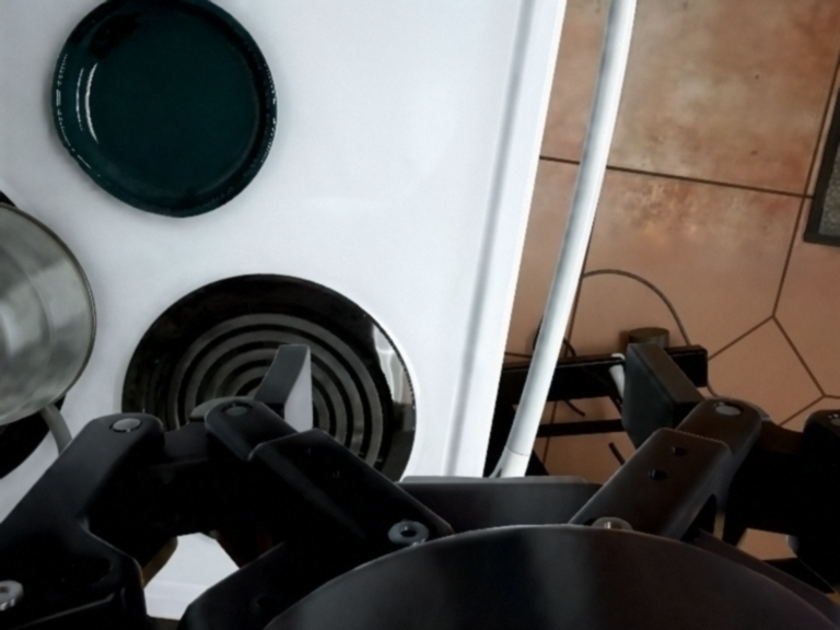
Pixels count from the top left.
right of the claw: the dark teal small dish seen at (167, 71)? No
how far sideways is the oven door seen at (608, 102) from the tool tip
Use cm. 11.6 centimeters to the right
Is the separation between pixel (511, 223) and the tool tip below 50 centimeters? Yes
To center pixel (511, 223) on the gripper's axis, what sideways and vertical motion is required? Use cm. 4.5 centimeters to the right / 2.2 centimeters down
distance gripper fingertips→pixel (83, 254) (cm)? 37.8 centimeters
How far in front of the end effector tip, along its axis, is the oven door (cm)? 37.7 centimeters
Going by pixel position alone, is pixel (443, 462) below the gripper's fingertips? Yes
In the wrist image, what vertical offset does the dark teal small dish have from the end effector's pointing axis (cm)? 6.8 centimeters up
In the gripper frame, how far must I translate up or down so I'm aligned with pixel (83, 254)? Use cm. 4.2 centimeters down
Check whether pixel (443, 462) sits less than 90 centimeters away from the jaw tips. Yes
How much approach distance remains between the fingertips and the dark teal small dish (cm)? 30.5 centimeters
